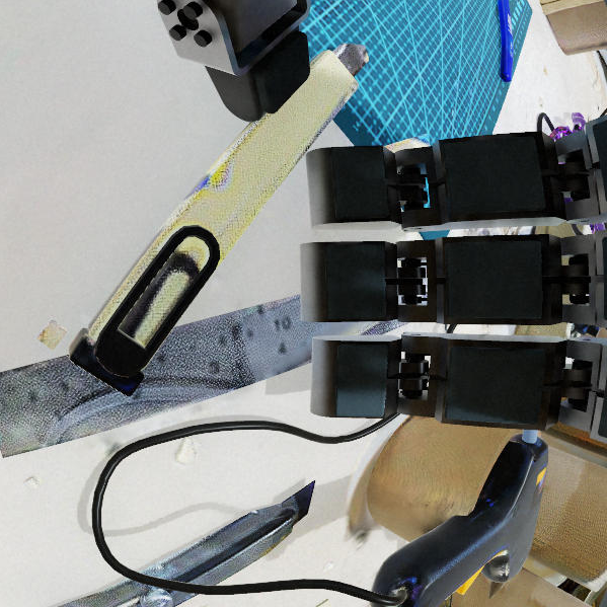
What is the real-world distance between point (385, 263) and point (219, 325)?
55mm

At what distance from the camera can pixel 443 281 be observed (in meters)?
0.118

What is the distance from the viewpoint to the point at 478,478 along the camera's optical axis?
0.133 m

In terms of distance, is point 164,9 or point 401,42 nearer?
point 164,9

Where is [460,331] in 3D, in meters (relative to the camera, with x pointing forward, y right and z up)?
(0.196, 0.086, -0.015)

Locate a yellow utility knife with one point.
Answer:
(276, 145)

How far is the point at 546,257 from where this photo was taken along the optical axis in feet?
0.319

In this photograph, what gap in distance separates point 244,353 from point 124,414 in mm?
44

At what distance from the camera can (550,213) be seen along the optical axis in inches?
3.74

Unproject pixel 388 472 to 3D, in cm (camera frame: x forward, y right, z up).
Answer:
(16.8, 4.3, -8.0)

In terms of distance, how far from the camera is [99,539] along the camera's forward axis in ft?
0.293

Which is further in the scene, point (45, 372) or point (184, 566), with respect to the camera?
point (184, 566)

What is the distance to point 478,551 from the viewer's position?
0.114m

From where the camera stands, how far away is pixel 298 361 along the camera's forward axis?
13.6cm

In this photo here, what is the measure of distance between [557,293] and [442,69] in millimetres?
132

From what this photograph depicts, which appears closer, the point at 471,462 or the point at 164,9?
the point at 164,9

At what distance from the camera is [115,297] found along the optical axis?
0.088 m

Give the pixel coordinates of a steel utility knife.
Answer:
(190, 565)
